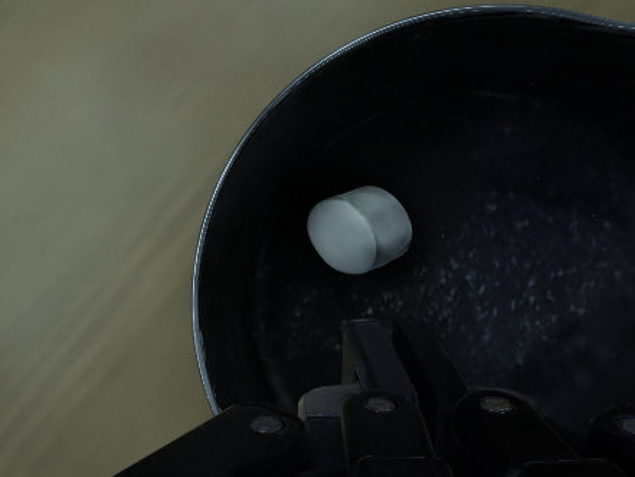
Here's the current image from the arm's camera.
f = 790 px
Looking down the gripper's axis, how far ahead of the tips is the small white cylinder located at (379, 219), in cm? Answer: Roughly 10.1 centimetres ahead of the tips.
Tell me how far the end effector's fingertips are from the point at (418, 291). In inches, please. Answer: My estimate: 5.0 inches.
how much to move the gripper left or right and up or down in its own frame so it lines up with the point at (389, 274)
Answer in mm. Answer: Shift 25 millimetres right and 20 millimetres down.
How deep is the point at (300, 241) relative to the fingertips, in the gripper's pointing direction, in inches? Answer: 5.2 inches.
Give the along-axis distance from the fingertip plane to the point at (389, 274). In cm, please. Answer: 12.3 centimetres forward.
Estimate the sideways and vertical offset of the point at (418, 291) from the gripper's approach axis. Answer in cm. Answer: It's 3.5 centimetres right and 2.5 centimetres down in the gripper's frame.
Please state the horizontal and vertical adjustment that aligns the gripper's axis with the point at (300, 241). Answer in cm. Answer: Move 0.7 centimetres left and 1.0 centimetres down.
